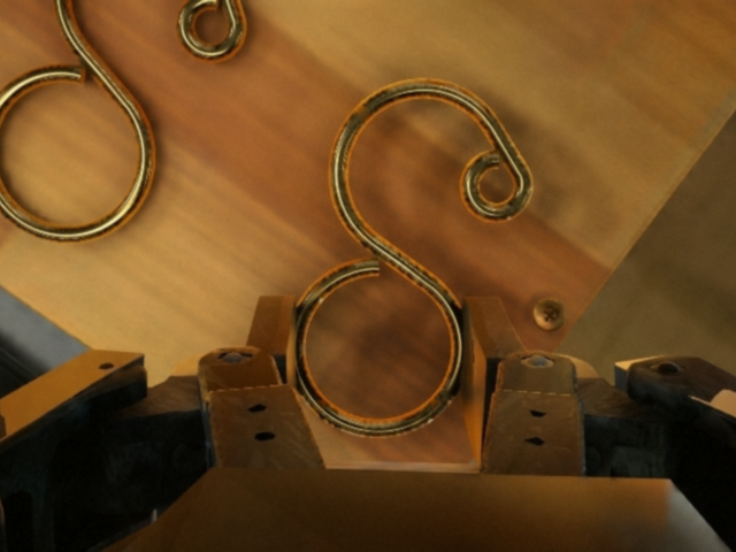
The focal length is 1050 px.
camera proximity the gold hook at pixel x=340, y=185 vs the point at x=428, y=513:
The point at x=428, y=513.
relative depth the point at x=476, y=171 wrt the point at x=8, y=420:
6.6 centimeters.
nearest to cam (the point at x=419, y=464|the point at x=173, y=422):
The point at x=419, y=464.
